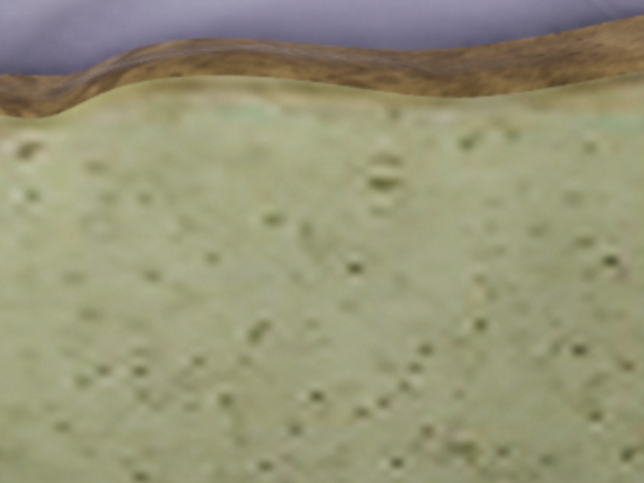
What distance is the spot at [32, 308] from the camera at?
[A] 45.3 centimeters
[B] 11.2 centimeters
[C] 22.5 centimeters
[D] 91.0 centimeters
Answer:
[C]
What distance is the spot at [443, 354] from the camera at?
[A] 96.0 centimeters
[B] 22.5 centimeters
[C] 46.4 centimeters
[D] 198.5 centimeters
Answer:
[B]
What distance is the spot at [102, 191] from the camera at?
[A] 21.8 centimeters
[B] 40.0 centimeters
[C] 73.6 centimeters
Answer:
[A]
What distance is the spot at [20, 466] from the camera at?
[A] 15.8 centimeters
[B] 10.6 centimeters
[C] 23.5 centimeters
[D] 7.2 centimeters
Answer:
[C]
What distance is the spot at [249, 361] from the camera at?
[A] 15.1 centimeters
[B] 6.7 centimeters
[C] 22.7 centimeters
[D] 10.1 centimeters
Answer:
[C]
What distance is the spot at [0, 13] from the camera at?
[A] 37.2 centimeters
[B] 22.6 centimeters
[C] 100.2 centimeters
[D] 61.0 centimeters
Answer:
[B]
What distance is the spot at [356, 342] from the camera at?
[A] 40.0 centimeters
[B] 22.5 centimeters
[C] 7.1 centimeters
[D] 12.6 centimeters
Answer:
[B]
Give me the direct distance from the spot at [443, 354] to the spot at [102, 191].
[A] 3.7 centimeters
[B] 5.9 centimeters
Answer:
[B]
